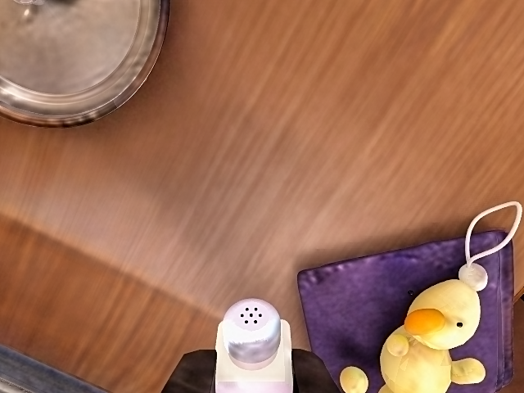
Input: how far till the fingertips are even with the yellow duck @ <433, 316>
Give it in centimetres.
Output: 2.1
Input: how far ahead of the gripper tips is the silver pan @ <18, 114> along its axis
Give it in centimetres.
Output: 3.4
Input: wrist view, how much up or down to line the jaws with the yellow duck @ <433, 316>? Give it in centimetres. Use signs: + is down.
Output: -1.3
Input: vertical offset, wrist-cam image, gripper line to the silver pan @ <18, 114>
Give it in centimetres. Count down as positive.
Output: -10.0
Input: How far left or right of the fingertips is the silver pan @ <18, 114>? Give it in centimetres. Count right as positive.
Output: -10.1
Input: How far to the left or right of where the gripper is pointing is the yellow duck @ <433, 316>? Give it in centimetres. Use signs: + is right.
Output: +7.9
